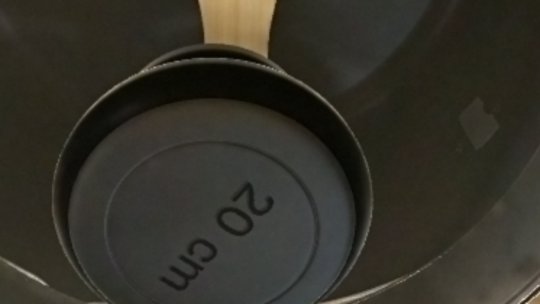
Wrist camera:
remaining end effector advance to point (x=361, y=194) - 1 centimeter
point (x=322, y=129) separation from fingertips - 3 centimeters
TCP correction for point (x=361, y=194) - 2 centimeters to the right, then 1 centimeter up
